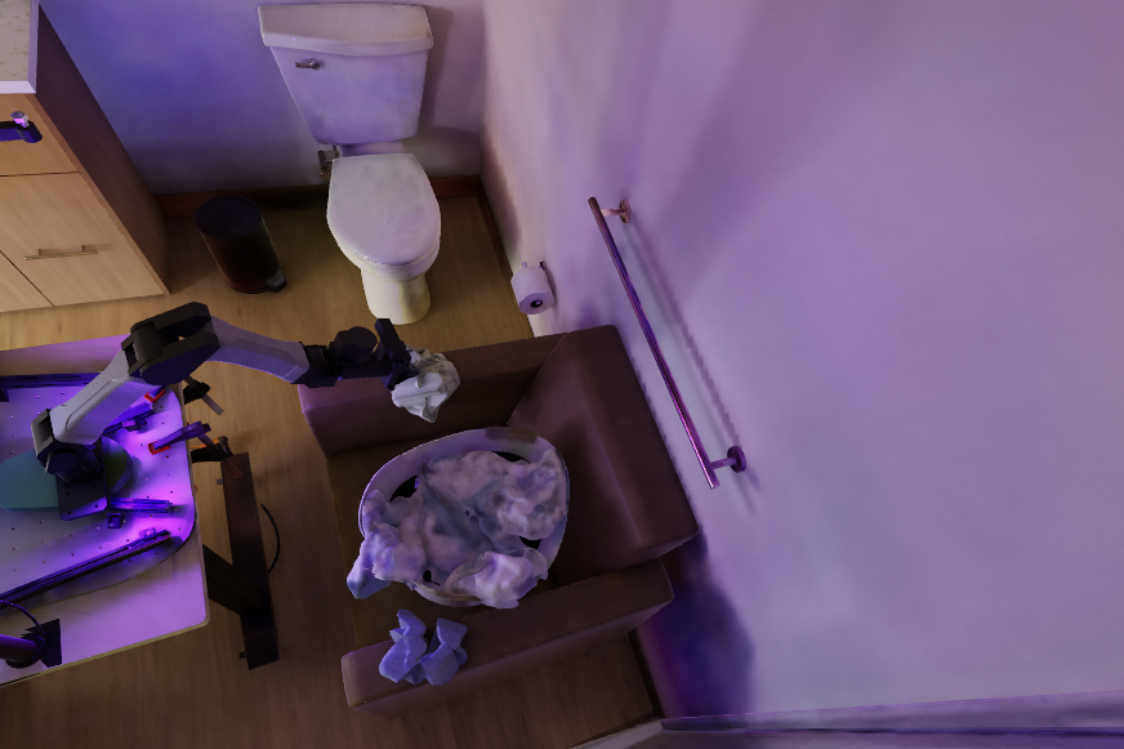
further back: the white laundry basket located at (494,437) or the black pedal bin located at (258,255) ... the black pedal bin
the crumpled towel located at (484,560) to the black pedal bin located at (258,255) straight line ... 5.4 ft
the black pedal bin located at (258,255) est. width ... 0.7 ft
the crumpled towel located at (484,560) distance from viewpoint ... 3.9 ft
